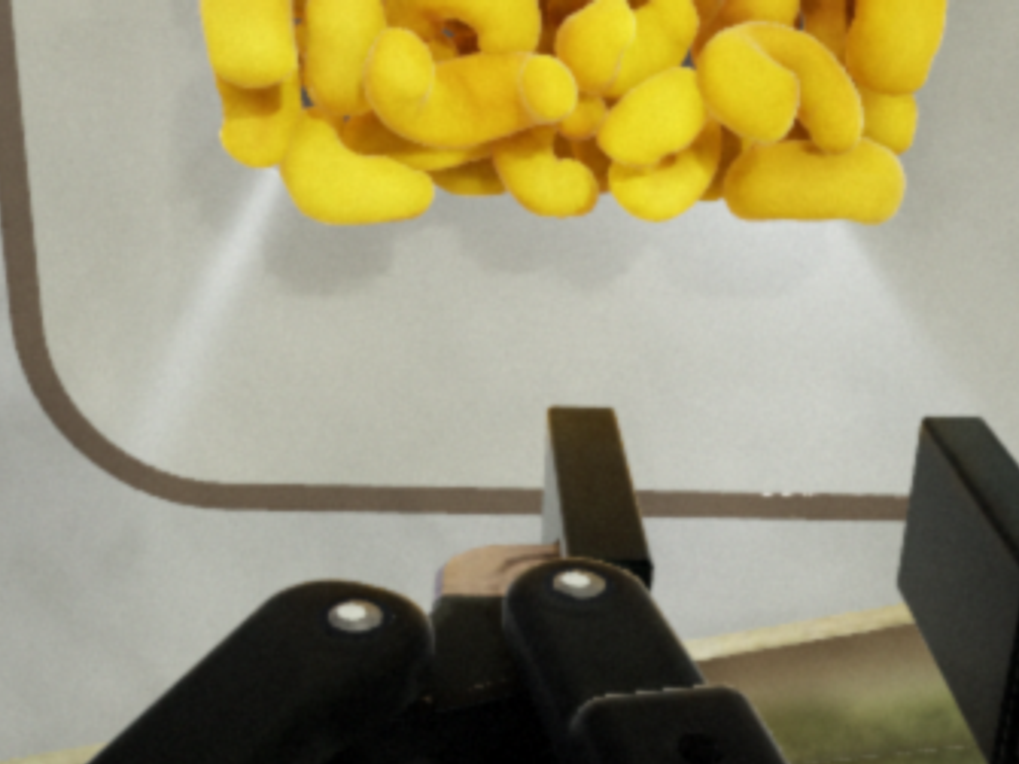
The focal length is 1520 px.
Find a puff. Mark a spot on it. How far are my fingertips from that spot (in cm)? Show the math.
Where the fingertips would meet: at (762, 488), depth ≈ 17.1 cm
Puff: at (536, 89), depth ≈ 27.6 cm
Ahead = object depth − fingertip depth = 27.6 − 17.1 = 10.5 cm
Right of the fingertips ≈ -2.3 cm
Down from the fingertips ≈ -6.9 cm
Distance = √(ahead² + right² + down²) = √(10.5² + (-2.3)² + (-6.9)²) = 12.8 cm
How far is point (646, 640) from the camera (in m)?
0.116
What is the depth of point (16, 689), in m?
0.390
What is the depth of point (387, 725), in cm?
11.6
